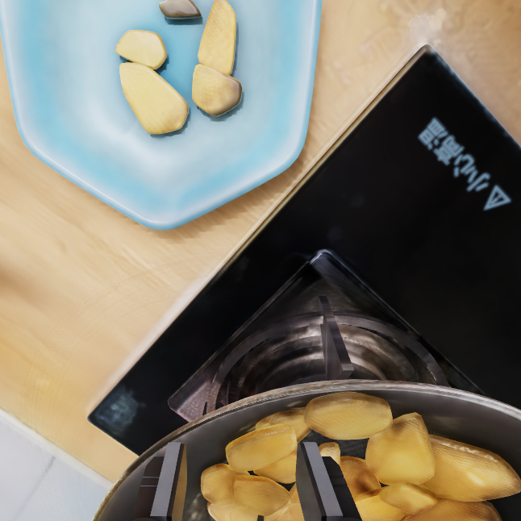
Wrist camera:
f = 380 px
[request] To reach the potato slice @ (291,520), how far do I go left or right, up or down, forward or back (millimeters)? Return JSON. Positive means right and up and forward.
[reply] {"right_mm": 48, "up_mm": -163, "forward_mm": 125}
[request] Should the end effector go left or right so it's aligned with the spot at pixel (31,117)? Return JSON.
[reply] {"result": "left"}
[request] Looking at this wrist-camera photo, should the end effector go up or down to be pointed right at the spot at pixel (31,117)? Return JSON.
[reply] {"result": "up"}
